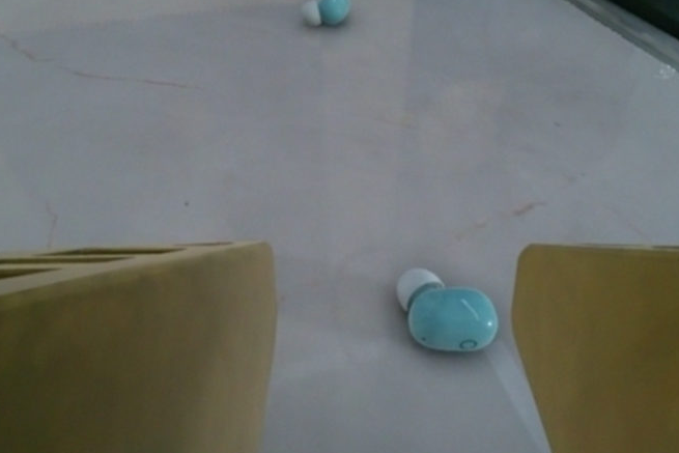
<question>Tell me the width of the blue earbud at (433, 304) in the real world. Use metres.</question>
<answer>Maybe 0.016 m.</answer>
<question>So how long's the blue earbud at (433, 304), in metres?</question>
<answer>Roughly 0.026 m.</answer>
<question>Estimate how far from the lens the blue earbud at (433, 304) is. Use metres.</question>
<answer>The camera is 0.122 m from the blue earbud at (433, 304).</answer>
